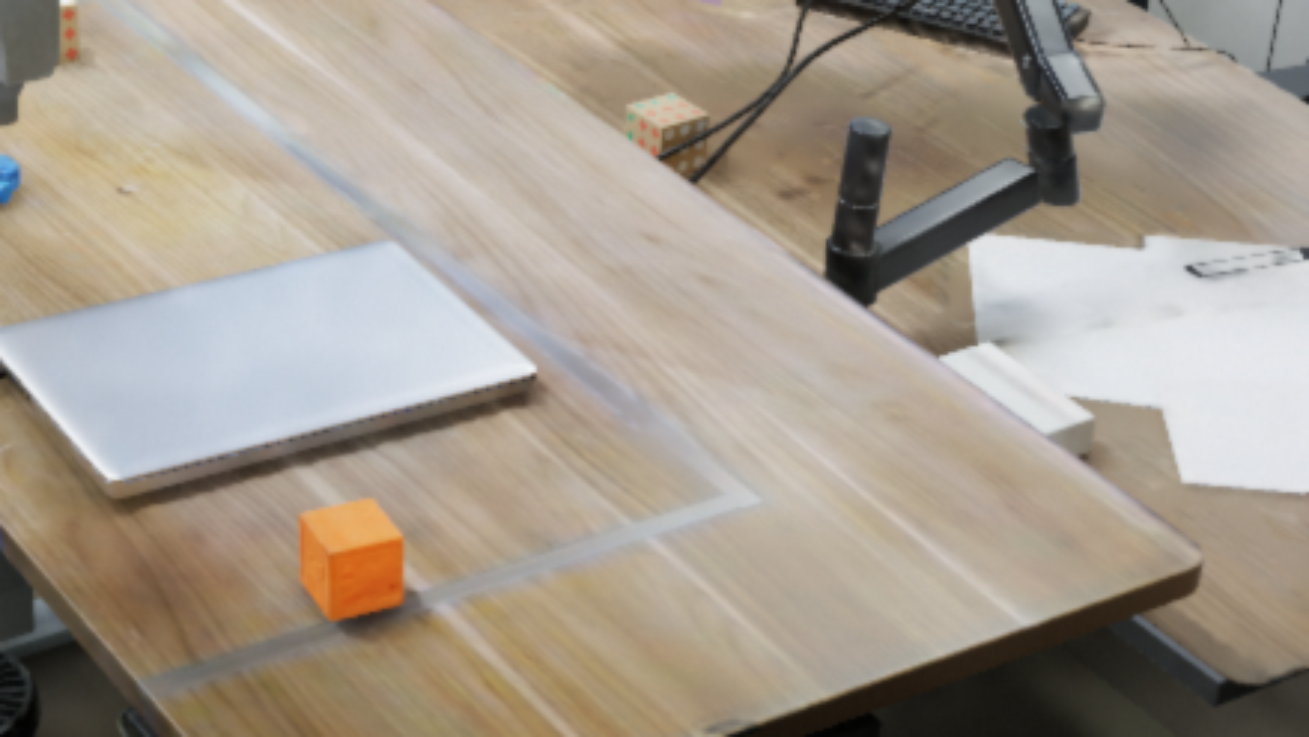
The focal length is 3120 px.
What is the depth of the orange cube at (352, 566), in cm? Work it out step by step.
Physical span ≈ 7.6 cm
Edge pixels: (339, 504), (363, 614)
Apparent span = sqrt((363 - 339)^2 + (614 - 504)^2) = 113 px
Depth = focal length * physical span / apparent span = 3120 * 7.6 / 113 = 209.8 cm
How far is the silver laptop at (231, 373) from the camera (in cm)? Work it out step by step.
Physical span ≈ 36.1 cm
Edge pixels: (39, 417), (482, 316)
Apparent span = sqrt((482 - 39)^2 + (417 - 316)^2) = 454 px
Depth = focal length * physical span / apparent span = 3120 * 36.1 / 454 = 248.1 cm
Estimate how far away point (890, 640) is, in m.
2.117
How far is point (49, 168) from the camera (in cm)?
264.8
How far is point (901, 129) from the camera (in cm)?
305.9
